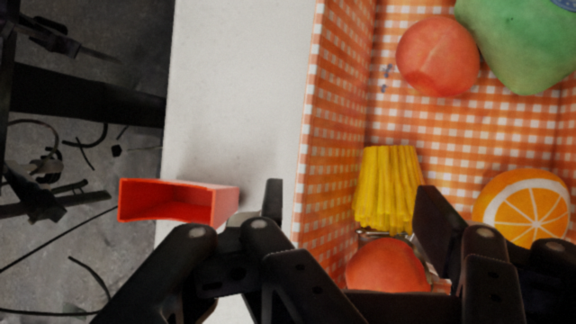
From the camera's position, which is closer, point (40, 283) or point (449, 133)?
point (449, 133)

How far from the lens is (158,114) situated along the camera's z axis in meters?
0.974

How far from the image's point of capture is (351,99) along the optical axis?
0.254m

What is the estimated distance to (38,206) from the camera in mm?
526

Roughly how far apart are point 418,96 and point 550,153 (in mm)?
96

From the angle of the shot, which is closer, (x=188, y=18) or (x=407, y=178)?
(x=407, y=178)

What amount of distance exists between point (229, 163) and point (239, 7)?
0.421 ft

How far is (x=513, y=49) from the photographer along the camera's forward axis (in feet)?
0.730

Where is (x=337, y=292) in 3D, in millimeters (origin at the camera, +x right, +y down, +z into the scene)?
(11, 29, 87)

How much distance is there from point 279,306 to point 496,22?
0.692 feet

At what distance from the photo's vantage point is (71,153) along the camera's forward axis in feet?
4.503

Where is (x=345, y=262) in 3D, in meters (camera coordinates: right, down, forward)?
(0.040, 0.070, 0.271)

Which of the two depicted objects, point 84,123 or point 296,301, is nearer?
point 296,301

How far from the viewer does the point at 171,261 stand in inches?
3.99

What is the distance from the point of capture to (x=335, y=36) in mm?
220

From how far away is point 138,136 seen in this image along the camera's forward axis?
4.311 feet

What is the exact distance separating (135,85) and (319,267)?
1.352 m
